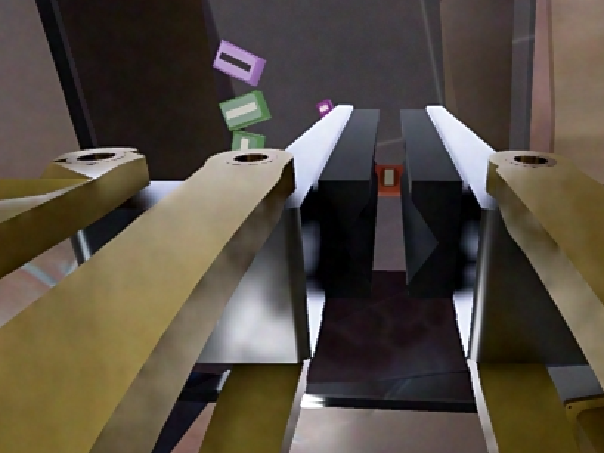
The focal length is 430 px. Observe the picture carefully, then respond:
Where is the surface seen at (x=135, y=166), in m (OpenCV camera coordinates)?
(-0.019, -0.007, 0.056)

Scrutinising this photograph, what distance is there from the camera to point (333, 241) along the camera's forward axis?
0.067 meters

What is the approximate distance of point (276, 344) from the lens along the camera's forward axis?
58 mm

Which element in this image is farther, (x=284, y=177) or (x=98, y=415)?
(x=284, y=177)

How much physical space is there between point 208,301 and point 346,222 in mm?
38

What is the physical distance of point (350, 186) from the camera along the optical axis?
63mm

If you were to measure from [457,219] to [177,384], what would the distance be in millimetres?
48

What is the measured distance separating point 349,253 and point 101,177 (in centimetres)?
3.4

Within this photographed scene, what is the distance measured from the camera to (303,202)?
53 millimetres

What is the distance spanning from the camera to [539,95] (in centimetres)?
23.5

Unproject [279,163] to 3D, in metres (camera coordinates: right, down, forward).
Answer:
(-0.002, -0.007, 0.051)

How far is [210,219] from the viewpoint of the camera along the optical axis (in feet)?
0.120

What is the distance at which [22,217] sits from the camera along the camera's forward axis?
0.134 ft

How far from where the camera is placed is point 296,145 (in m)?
0.080

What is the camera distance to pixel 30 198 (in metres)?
0.044

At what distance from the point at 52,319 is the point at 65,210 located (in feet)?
0.074

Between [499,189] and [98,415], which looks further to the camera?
[499,189]

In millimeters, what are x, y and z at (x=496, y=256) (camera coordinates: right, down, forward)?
(23, 4, 48)

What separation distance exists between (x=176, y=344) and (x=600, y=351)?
0.90 inches

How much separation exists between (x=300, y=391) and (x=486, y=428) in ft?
0.078
